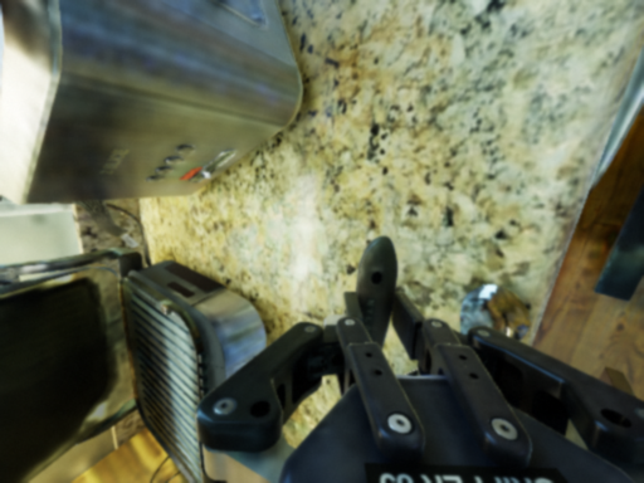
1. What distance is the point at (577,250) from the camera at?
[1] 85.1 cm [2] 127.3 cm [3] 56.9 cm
[1] 85.1 cm
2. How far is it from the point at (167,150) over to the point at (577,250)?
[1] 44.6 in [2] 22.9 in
[1] 44.6 in
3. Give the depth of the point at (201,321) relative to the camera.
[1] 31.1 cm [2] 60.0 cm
[1] 31.1 cm
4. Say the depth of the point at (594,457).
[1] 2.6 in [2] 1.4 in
[1] 2.6 in
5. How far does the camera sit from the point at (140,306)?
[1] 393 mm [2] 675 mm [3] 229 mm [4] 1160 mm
[1] 393 mm
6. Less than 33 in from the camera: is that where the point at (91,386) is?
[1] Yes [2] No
[1] Yes
